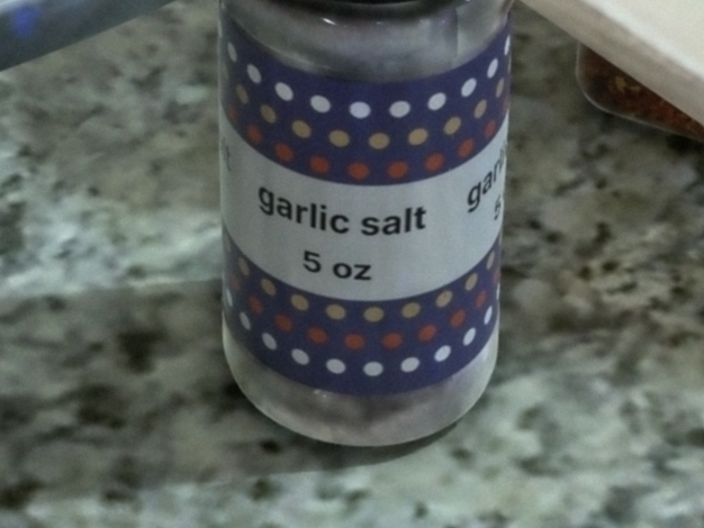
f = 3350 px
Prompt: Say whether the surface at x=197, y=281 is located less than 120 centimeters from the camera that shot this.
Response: Yes.

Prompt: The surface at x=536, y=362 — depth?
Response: 51.9 centimeters.

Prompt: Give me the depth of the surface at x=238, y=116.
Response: 46.9 centimeters.

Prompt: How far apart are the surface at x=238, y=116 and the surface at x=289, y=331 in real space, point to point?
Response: 3.7 centimeters.

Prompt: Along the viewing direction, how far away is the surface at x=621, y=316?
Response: 52.6 centimeters.

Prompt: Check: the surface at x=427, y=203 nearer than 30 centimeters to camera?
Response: No.

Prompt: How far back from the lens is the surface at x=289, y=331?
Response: 48.9 centimeters.

